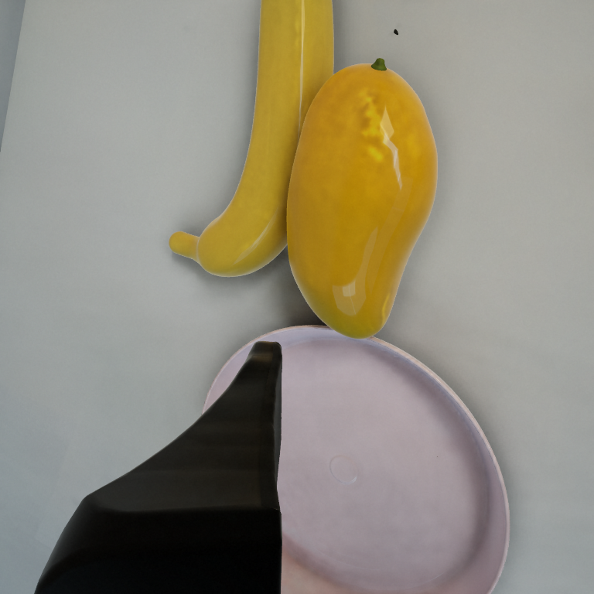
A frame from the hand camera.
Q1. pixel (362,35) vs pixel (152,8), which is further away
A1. Of pixel (362,35) and pixel (152,8), the one with the larger depth is pixel (152,8).

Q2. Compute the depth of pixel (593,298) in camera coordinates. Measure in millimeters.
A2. Pixel (593,298) lies at roughly 210 millimeters from the camera.

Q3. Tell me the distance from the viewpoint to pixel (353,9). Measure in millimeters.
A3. The camera is separated from pixel (353,9) by 236 millimeters.

